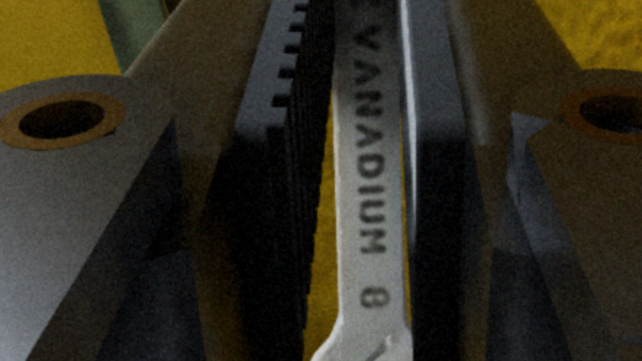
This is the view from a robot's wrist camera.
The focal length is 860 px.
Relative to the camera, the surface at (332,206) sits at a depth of 175 mm.
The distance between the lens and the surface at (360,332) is 125 mm.
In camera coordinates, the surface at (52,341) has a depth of 30 mm.
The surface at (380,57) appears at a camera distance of 113 mm.
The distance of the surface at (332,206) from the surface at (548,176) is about 139 mm.
